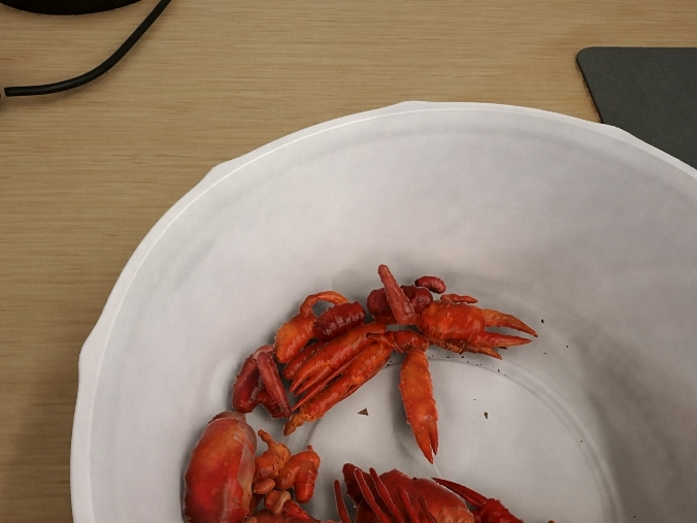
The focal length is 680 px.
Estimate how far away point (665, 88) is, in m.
0.421
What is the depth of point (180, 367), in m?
0.245
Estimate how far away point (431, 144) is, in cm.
26.4
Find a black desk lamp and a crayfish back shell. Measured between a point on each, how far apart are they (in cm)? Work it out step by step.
Black desk lamp: pixel (160, 7), depth ≈ 44.6 cm
Crayfish back shell: pixel (222, 471), depth ≈ 23.2 cm
Gap across the image ≈ 26.2 cm
Depth gap = 44.6 - 23.2 = 21.4 cm
Straight-line distance = √(gap across the image² + depth gap²) = √(26.2² + 21.4²) = 33.8 cm
